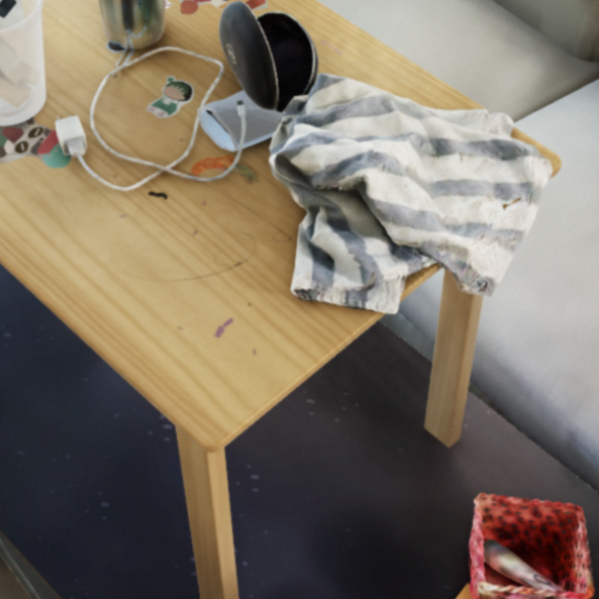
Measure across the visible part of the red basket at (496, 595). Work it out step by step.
Physical size ≈ 14.6 cm
Edge pixels: (469, 555), (591, 569)
Size in the image = √((591 − 469)² + (569 − 555)²) = 123 px
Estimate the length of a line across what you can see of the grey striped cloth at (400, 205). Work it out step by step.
Physical size ≈ 26.3 cm
Edge pixels: (274, 177), (527, 234)
Size in the image = √((527 − 274)² + (234 − 177)²) = 259 px
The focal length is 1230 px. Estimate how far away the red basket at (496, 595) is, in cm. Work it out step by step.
Distance = focal length × physical size / size in the image = 1230 × 14.6 / 123 = 146.0 cm
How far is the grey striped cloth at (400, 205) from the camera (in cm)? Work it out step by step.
Distance = focal length × physical size / size in the image = 1230 × 26.3 / 259 = 124.9 cm
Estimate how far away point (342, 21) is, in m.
1.416
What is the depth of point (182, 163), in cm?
127.6
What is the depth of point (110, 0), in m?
1.332
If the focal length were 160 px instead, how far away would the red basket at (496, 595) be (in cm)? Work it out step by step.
Distance = focal length × physical size / size in the image = 160 × 14.6 / 123 = 19.0 cm
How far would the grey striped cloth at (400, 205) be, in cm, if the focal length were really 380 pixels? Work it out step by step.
Distance = focal length × physical size / size in the image = 380 × 26.3 / 259 = 38.6 cm
